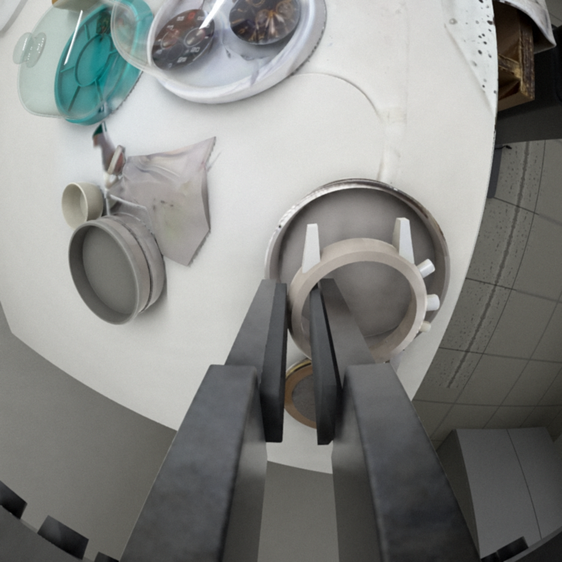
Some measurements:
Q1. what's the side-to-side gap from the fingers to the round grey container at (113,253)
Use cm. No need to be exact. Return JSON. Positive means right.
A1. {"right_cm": -11}

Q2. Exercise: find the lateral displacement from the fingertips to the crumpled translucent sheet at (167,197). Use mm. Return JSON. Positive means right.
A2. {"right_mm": -68}

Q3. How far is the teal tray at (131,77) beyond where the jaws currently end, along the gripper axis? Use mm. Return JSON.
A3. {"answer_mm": 75}

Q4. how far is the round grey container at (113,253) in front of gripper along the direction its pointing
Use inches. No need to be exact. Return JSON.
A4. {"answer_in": 3}

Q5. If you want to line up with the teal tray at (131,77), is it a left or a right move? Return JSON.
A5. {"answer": "left"}

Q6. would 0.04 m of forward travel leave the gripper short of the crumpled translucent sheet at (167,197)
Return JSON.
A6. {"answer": true}

